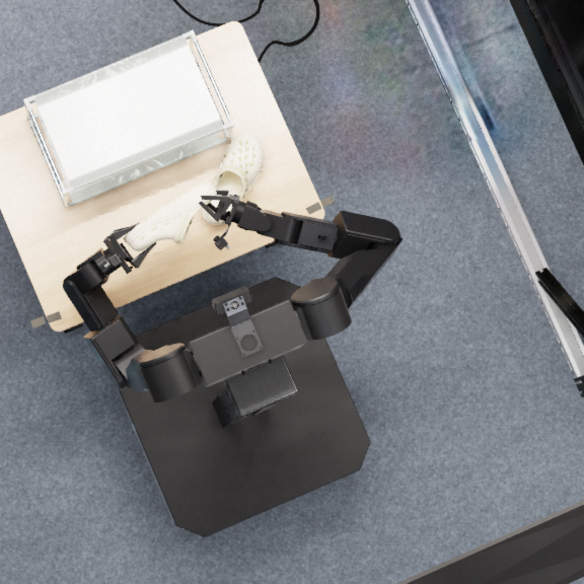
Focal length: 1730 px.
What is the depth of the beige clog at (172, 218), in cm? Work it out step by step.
Real span ≈ 10.2 cm
Edge pixels: (163, 204), (185, 238)
Span in the image = sqrt((185 - 163)^2 + (238 - 204)^2) = 40 px
Distance = focal length * real span / span in the image = 1730 * 10.2 / 40 = 441.1 cm
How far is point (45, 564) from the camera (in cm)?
512.2
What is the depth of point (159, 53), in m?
4.492
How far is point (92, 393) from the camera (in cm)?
519.0
